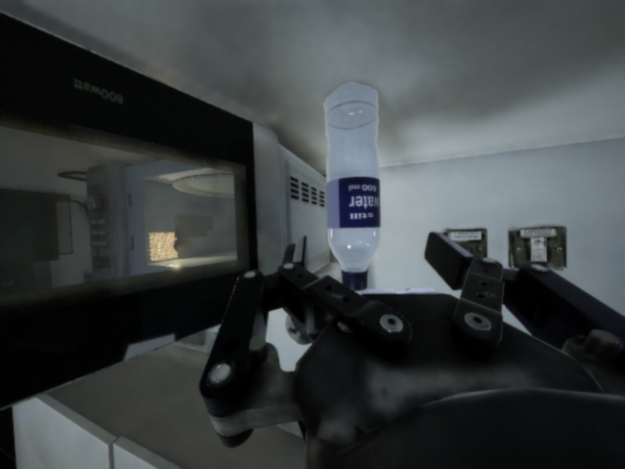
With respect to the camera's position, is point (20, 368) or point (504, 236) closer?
point (20, 368)

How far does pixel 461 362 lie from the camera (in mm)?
61

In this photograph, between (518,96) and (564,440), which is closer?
(564,440)

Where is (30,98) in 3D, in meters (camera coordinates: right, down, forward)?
(-0.180, -0.087, 0.136)

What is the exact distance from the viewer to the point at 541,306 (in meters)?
0.090

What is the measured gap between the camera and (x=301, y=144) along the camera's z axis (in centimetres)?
37.9

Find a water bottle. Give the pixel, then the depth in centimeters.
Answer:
(349, 236), 22.3 centimeters

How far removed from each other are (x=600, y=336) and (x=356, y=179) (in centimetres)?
18.1

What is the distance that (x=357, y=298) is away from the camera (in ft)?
0.253

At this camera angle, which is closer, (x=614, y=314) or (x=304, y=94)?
(x=614, y=314)

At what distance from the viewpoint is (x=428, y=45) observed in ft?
0.582

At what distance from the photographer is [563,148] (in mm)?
404

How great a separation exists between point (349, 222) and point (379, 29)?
156 mm

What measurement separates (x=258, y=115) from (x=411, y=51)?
0.185 metres

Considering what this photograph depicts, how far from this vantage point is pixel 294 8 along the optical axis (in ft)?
0.474

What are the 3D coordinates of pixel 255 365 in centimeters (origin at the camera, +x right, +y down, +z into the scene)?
(-1.9, 4.3, 6.9)

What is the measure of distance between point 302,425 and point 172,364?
1022 mm

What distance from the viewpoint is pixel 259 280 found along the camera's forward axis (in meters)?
0.100
